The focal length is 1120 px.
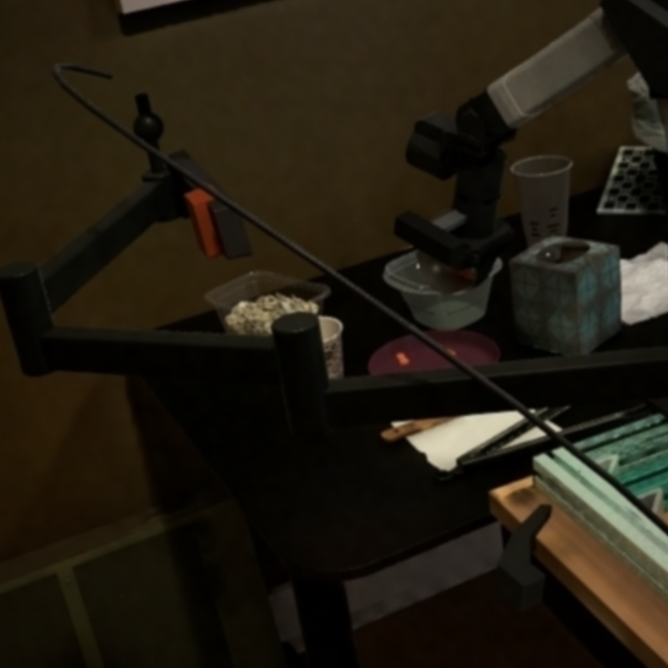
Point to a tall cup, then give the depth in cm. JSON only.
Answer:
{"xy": [539, 207], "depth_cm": 181.5}

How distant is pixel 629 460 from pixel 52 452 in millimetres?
1056

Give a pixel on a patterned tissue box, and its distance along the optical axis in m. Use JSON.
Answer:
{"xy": [545, 302], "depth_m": 1.570}

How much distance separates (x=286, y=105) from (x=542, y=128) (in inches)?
20.61

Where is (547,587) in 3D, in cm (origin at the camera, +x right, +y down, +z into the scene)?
(21.5, 25.6, 113.9)

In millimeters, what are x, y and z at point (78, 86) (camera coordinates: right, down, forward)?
(-391, -380, 1722)

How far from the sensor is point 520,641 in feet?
7.03

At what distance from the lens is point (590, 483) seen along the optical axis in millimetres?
1140

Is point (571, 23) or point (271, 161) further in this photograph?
point (571, 23)

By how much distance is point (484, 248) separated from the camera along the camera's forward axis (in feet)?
4.54

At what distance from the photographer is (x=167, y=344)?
766 mm

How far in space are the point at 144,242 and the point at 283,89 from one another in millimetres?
343

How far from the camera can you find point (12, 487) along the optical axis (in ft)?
6.22

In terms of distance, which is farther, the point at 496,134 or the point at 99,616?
the point at 99,616

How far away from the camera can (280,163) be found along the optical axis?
1.91 m

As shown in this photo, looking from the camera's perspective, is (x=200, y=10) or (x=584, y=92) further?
(x=584, y=92)

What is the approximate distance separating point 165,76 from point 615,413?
87.5cm

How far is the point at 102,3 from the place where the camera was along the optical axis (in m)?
1.70

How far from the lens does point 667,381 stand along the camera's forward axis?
716 millimetres
